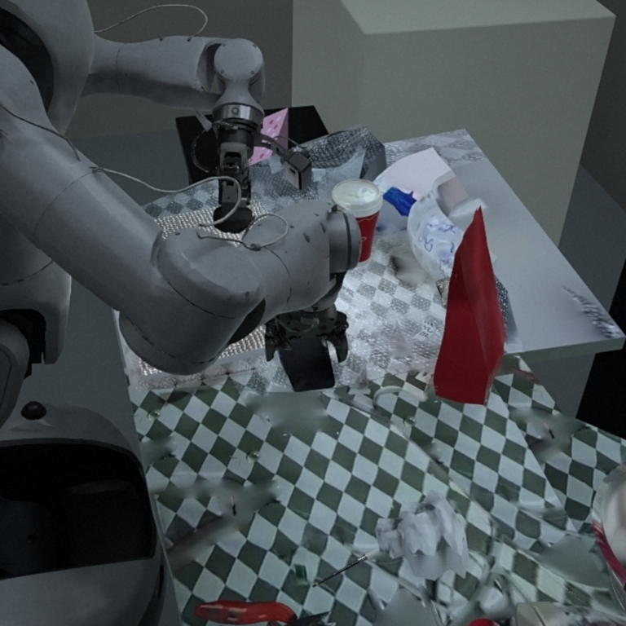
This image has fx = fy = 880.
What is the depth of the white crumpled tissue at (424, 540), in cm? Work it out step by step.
Physical size ≈ 9.6 cm
Endpoints: (401, 506), (446, 571)
Size in pixels = √((446 − 401)² + (571 − 506)²) = 79 px
Distance = focal length × physical size ÷ size in pixels = 880 × 9.6 ÷ 79 = 106.9 cm
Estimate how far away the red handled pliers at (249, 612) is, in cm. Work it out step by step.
Physical size ≈ 15.0 cm
Endpoints: (194, 611), (329, 614)
Size in pixels = √((329 − 194)² + (614 − 611)²) = 135 px
Distance = focal length × physical size ÷ size in pixels = 880 × 15.0 ÷ 135 = 97.8 cm
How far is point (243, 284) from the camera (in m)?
0.784
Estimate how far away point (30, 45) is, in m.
0.912
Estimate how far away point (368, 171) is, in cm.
164.2
